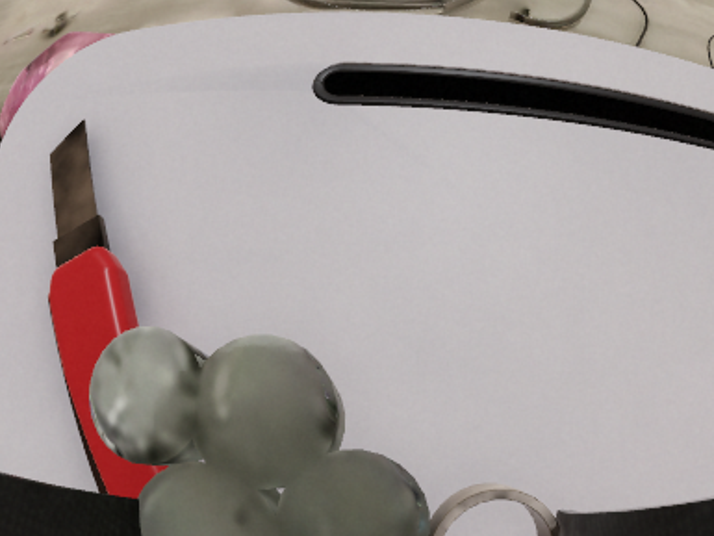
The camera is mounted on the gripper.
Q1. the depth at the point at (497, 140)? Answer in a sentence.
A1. The point at (497, 140) sits about 158mm away.

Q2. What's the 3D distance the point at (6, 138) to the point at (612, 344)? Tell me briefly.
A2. Close to 270mm.

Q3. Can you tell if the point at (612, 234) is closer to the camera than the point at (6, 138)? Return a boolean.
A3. true

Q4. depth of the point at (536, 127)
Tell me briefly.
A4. Looks like 160mm.

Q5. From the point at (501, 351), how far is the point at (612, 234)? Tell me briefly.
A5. Best guess: 59mm.

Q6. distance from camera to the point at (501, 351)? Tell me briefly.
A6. About 134mm from the camera.

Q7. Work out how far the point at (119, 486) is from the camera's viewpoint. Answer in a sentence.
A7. Its depth is about 112mm.

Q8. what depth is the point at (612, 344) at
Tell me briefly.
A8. Around 132mm.

